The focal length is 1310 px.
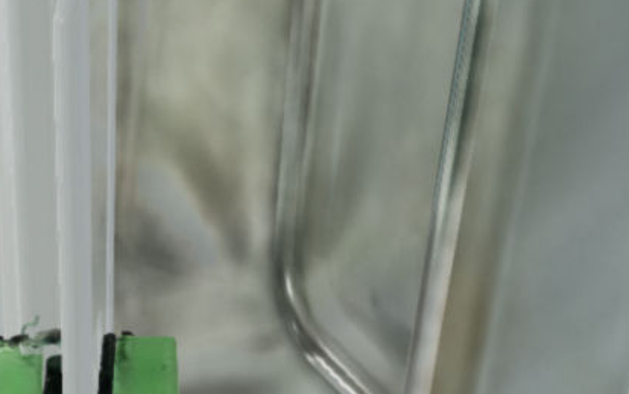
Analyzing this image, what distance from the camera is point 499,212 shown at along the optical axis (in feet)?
0.573

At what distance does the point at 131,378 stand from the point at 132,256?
158 millimetres

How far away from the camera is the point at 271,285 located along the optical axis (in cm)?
32.0

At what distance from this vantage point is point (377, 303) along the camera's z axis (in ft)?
0.947

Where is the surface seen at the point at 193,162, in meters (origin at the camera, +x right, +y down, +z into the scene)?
(-0.027, -0.008, 0.295)

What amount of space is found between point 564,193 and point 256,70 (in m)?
0.121

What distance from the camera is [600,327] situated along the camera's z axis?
0.205 metres

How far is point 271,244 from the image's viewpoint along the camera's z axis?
0.316 meters

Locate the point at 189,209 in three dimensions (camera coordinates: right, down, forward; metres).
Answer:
(-0.029, 0.003, 0.300)

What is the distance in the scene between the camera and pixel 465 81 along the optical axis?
156 millimetres

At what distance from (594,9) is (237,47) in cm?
12.8

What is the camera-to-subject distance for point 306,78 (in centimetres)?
29.5

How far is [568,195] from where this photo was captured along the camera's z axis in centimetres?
18.4

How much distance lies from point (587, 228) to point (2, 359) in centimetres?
8.8

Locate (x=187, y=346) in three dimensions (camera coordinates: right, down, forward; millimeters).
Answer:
(-30, 35, 308)

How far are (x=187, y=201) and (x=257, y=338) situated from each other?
1.57 inches

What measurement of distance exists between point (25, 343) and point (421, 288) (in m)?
0.056

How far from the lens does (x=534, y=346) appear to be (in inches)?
7.72
